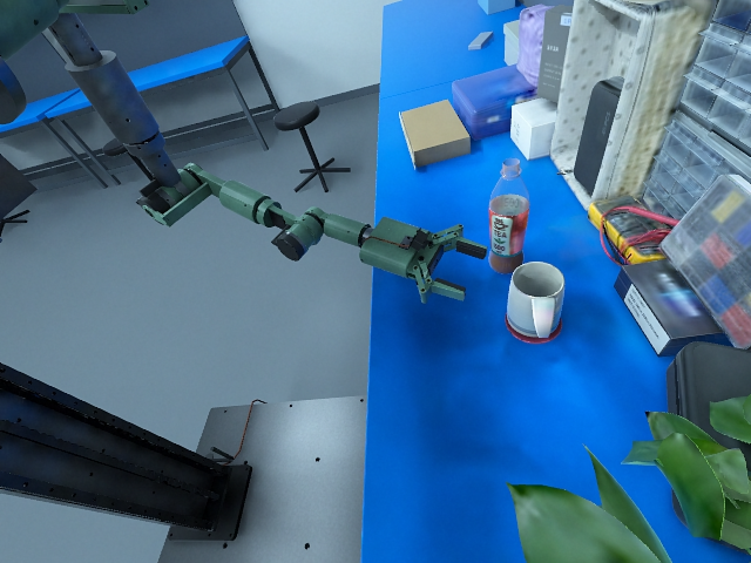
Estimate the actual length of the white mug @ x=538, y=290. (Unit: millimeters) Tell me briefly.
122 millimetres or so.
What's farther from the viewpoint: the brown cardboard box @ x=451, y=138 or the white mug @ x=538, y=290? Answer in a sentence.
The more distant is the brown cardboard box.
